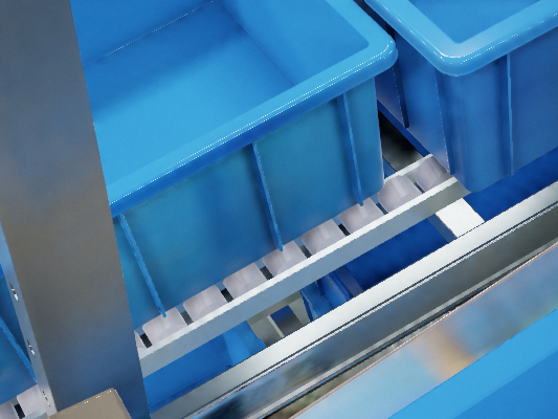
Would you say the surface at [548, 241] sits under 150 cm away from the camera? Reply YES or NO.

YES

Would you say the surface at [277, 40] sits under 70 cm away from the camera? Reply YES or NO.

NO

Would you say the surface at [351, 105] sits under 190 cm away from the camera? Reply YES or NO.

YES

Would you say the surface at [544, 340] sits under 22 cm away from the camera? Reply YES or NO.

NO

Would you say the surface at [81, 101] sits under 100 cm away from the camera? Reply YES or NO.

YES

